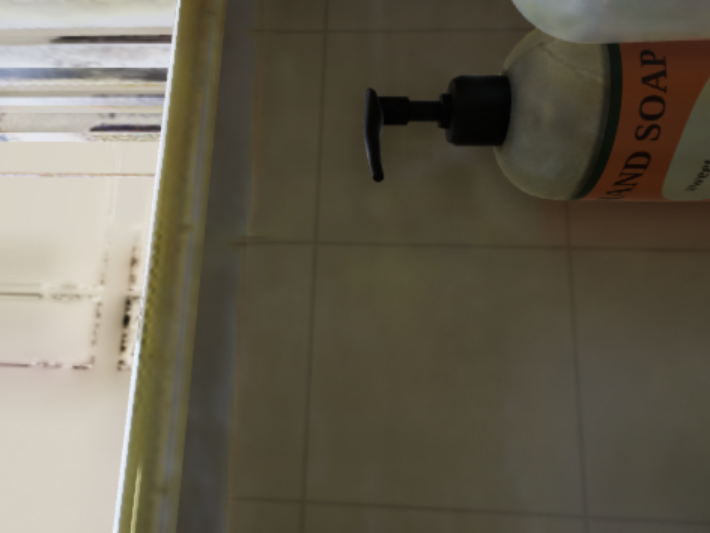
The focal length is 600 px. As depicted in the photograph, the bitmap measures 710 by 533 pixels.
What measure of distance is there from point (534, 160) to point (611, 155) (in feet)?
0.083

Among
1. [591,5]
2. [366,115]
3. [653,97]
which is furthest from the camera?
[366,115]

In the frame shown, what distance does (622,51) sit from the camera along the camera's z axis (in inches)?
8.22

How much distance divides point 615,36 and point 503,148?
0.194 ft

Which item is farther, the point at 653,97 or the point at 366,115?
the point at 366,115

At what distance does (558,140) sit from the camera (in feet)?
0.702

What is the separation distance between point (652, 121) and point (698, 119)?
0.015 metres

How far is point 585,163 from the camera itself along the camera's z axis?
217 mm

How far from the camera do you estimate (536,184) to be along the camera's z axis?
0.761 ft

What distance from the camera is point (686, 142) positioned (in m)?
0.213

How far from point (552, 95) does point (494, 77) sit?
29 mm

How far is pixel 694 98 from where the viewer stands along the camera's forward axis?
208 mm

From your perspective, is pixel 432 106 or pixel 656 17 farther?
pixel 432 106

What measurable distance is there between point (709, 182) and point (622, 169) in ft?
0.113

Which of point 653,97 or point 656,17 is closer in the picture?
point 656,17

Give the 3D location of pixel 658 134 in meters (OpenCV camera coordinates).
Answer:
(0.103, -0.044, 0.211)

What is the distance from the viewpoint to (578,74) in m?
0.208

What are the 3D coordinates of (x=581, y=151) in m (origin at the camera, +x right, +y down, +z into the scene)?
(0.078, -0.040, 0.214)

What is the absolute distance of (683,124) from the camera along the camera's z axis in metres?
0.210

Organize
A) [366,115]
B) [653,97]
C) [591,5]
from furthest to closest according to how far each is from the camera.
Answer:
[366,115] > [653,97] > [591,5]

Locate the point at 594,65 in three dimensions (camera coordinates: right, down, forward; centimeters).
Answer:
(8.0, -6.7, 20.8)

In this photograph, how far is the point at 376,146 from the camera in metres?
0.223

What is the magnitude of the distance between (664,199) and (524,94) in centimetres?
7.2
